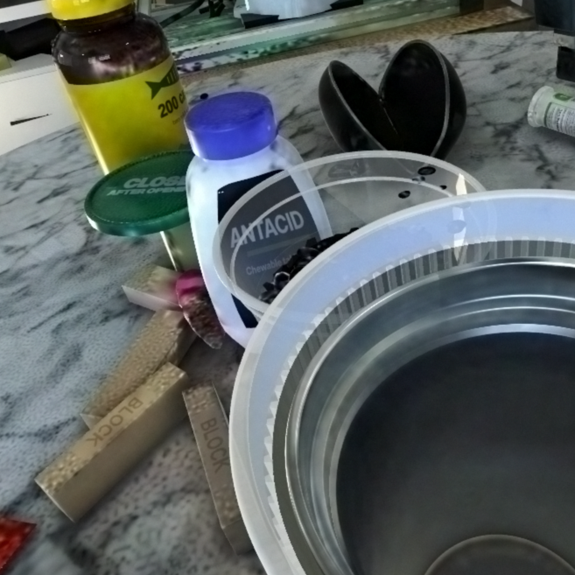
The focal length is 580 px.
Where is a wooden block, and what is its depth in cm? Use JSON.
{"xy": [85, 481], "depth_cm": 25.4}
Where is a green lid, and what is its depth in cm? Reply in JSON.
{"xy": [133, 189], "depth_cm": 35.1}
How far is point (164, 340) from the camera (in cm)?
31.9
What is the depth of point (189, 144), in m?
0.45
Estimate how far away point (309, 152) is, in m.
0.50
